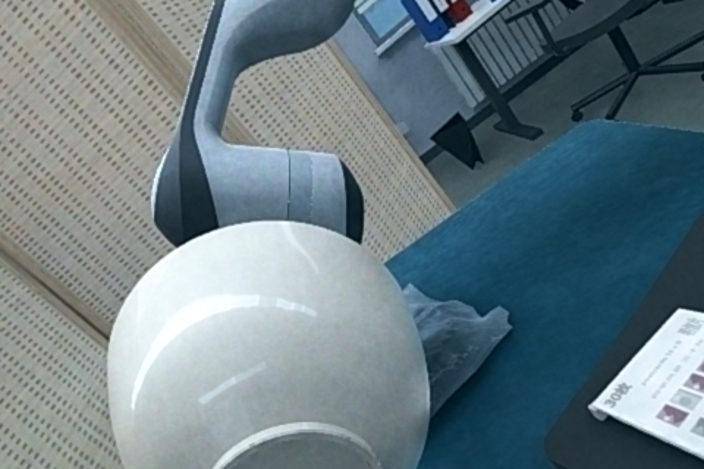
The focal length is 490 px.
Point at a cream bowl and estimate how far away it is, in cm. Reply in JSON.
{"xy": [214, 387], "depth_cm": 12.5}
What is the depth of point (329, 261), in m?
0.15
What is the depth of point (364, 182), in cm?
109.2
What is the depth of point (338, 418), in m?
0.13
